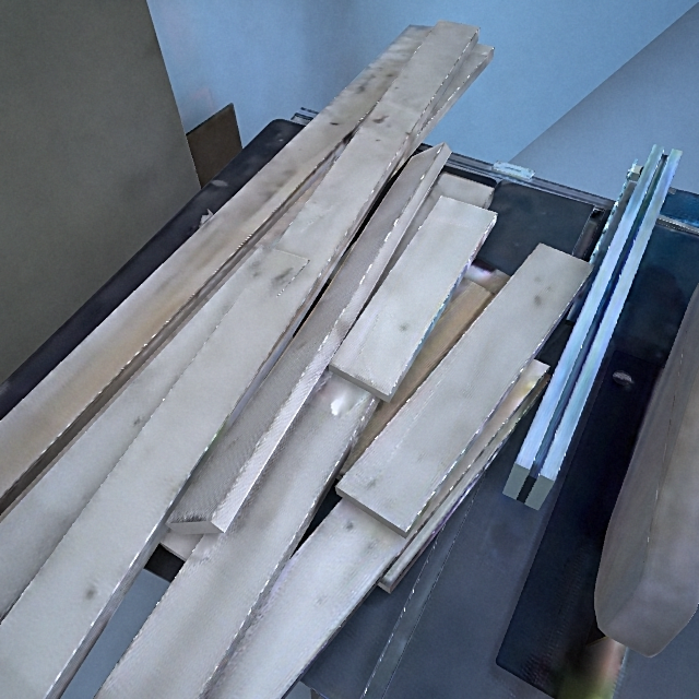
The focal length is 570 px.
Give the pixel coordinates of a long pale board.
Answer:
(59,601)

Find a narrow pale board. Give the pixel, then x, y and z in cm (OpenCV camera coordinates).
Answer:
(204, 508), at (-10.3, 11.3, 40.6)

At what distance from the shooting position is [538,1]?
152.6cm

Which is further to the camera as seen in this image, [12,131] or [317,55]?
[317,55]

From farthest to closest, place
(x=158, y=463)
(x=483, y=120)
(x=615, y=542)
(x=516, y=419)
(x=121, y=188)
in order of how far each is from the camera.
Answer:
1. (x=483, y=120)
2. (x=121, y=188)
3. (x=516, y=419)
4. (x=158, y=463)
5. (x=615, y=542)

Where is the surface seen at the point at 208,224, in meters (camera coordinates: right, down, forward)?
(-0.163, -0.144, 0.657)

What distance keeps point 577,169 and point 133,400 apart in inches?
70.86

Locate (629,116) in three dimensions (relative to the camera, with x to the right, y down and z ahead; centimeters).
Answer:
(100.1, -83.3, 203.9)

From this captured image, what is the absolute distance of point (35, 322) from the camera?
813 mm

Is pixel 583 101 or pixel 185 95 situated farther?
pixel 583 101

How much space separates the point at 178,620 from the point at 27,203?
0.567 meters

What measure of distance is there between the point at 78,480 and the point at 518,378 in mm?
374

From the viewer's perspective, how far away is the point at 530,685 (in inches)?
15.40

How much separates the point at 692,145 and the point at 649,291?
1.705 meters

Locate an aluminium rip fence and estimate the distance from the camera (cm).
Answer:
(571,392), 46.2 cm

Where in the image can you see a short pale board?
[438,269]

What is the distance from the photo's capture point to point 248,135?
1.045 m

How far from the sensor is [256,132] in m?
1.054

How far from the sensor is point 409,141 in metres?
0.686

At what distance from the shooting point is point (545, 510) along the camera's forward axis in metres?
0.460

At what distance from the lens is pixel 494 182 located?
0.696 metres
